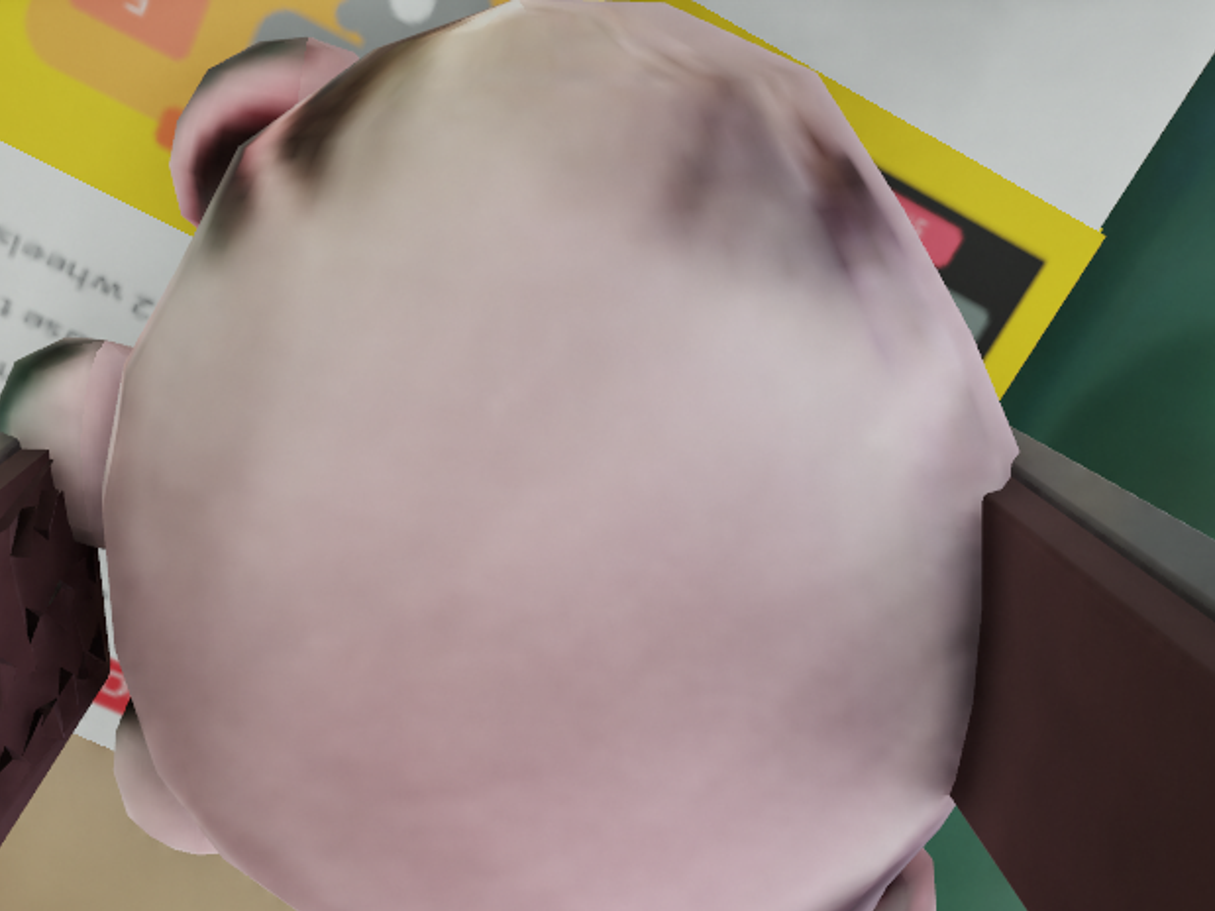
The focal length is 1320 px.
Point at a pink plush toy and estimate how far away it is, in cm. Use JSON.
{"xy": [574, 464], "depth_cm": 6.9}
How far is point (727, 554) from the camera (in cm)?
6.9
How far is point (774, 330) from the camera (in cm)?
6.9
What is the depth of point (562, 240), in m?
0.069
